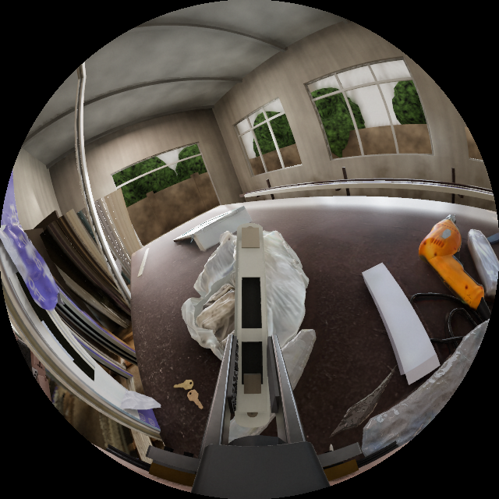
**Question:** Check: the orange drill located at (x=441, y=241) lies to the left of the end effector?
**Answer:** No

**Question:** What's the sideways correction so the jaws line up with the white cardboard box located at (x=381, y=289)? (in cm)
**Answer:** 24.1 centimetres to the right

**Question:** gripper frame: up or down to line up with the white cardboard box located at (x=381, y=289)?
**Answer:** Down

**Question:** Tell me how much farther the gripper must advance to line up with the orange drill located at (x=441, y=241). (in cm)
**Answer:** 10.6 centimetres

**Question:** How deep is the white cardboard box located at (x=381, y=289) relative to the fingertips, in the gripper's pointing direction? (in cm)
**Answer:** 13.0 centimetres

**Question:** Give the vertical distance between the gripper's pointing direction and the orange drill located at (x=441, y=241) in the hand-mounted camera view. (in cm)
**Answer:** 6.6 centimetres up

